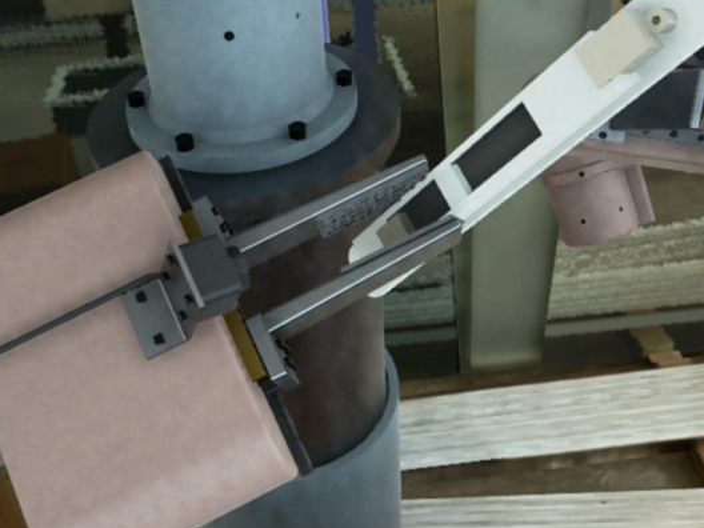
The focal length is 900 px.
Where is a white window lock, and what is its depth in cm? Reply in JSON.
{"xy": [670, 35], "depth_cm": 29.8}
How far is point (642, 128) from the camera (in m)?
0.431
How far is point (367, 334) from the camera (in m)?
0.595
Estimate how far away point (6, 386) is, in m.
0.345
